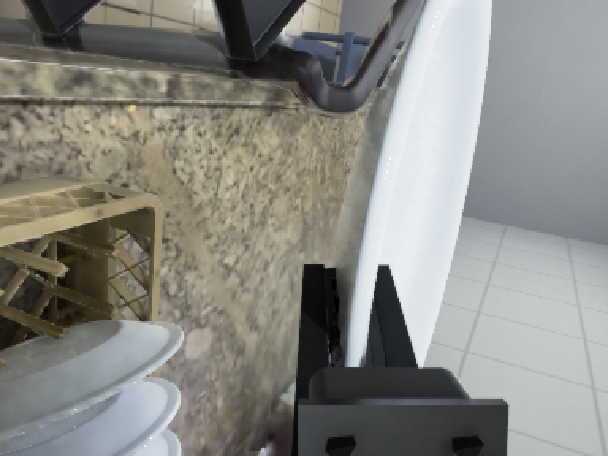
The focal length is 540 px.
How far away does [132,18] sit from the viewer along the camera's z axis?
1.733 m

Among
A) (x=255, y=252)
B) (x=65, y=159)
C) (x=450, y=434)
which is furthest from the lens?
(x=255, y=252)

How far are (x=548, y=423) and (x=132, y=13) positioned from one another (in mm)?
1659

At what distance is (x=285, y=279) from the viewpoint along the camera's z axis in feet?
3.703

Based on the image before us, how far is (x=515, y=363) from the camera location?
1.504 metres

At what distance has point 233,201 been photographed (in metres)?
0.855

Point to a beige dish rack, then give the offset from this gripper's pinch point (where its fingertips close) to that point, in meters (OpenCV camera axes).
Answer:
(56, 197), offset (-0.215, -0.049, 0.265)

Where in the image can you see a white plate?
(29,387)

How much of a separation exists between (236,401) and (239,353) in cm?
10.4

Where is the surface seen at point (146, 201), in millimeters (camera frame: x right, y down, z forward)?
(-141, -23, 486)

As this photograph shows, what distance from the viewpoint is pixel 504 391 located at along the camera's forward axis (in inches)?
53.08

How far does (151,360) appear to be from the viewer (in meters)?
0.383

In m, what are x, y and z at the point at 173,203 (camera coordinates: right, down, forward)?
(-0.171, -0.032, 0.709)

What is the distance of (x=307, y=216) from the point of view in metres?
1.169

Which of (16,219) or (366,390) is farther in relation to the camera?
(16,219)

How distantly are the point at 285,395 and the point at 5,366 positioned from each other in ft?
2.905

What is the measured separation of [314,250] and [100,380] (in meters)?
0.914

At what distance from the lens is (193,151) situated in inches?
28.59

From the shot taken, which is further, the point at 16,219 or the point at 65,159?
the point at 65,159
